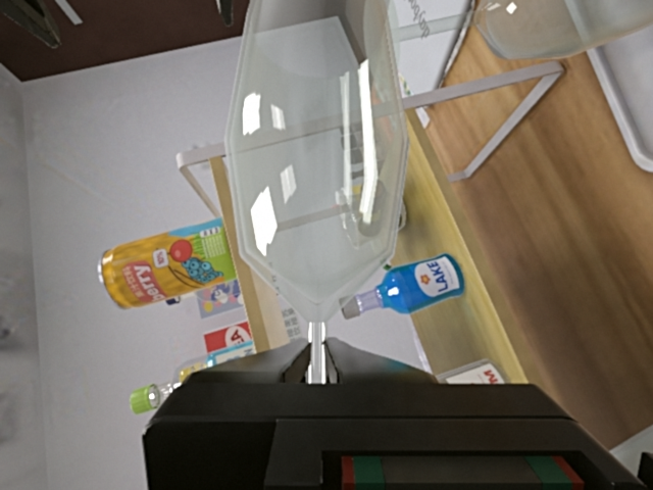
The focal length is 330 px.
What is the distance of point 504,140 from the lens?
42.2 cm

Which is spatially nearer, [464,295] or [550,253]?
[464,295]

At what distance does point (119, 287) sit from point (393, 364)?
0.843 feet

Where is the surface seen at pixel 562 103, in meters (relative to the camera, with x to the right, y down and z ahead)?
(0.236, -0.141, 0.331)

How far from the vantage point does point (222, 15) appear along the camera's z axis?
19.3 centimetres

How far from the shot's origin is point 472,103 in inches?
18.13

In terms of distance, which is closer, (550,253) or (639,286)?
(639,286)

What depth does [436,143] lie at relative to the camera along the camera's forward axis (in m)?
0.584

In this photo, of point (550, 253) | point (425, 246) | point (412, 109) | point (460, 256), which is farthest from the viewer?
point (550, 253)

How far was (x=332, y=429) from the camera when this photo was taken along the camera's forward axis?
0.156ft

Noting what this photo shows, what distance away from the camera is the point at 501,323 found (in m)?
0.241

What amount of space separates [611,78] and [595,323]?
0.251 metres

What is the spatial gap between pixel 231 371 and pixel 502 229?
0.494m

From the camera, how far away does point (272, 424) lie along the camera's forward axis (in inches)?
1.97

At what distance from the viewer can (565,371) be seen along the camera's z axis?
433 mm

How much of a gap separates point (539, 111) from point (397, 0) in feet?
1.111

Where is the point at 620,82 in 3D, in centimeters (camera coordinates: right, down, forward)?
(23.9, -13.2, 26.9)
